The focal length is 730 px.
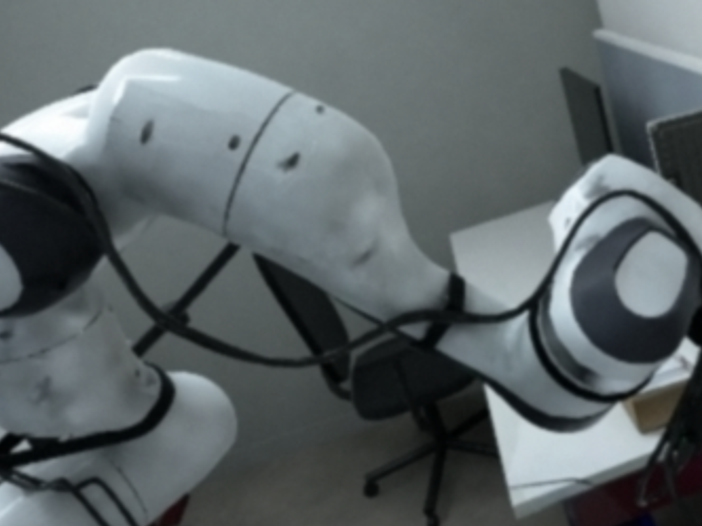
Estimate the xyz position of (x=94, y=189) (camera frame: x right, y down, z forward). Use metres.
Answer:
(-0.152, -0.048, 0.499)

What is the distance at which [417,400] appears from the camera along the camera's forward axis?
2.422 m

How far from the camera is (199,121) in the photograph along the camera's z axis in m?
0.463

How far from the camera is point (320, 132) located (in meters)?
0.467

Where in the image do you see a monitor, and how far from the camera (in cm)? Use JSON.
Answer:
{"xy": [595, 138], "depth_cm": 224.5}

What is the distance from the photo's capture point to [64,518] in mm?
695

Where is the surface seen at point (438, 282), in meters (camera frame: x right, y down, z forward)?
(0.071, 0.014, 0.566)

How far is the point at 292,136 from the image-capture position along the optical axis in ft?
1.514

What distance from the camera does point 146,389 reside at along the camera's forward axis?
715mm

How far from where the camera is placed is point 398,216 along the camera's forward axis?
525mm

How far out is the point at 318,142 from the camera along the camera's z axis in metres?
0.463
